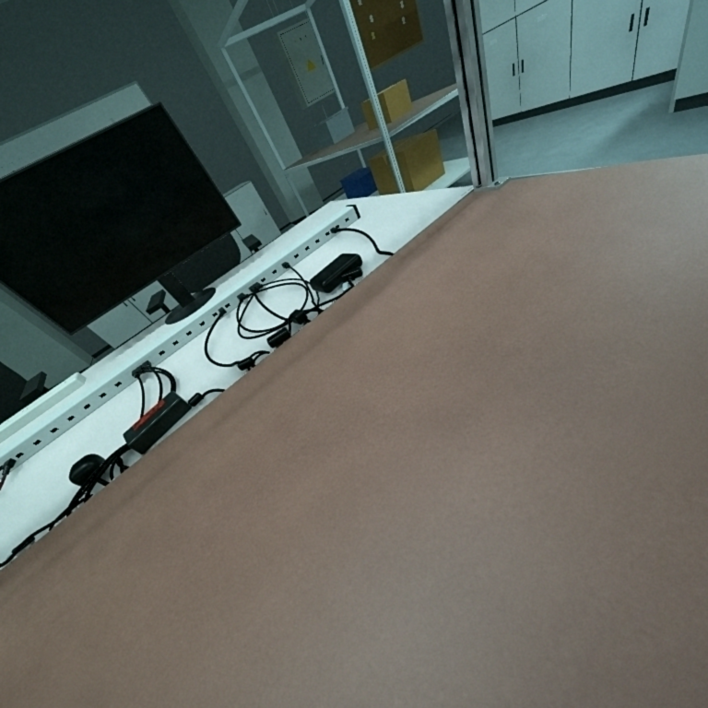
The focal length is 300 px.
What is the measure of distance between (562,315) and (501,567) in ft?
0.894

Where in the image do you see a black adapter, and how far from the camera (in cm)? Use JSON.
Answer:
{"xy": [345, 266], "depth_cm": 64.8}

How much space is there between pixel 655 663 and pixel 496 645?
7.9 cm

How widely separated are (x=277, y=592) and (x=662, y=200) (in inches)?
26.13

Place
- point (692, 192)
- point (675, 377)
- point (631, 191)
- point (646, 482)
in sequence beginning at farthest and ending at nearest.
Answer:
point (631, 191) > point (692, 192) > point (675, 377) > point (646, 482)

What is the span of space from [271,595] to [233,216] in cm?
103.2

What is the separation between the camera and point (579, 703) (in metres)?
0.160

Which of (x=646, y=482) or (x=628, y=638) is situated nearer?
(x=628, y=638)

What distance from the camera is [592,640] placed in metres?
0.173

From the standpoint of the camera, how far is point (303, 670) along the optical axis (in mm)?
217

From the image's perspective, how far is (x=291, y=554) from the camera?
0.279 metres

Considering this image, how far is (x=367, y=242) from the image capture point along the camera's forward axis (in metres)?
0.771

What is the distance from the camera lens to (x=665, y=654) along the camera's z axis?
0.525 ft

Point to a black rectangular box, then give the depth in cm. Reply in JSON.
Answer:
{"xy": [147, 429], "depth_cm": 50.2}

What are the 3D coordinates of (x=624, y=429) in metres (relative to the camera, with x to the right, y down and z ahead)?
(0.217, 0.060, 0.241)

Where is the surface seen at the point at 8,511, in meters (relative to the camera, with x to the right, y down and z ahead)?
(-0.643, 0.293, 0.559)

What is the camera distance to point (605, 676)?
0.163 metres

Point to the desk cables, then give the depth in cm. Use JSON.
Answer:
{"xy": [119, 452], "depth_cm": 51.1}

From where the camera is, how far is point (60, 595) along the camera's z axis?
35.9 cm

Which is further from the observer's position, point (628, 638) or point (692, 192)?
point (692, 192)
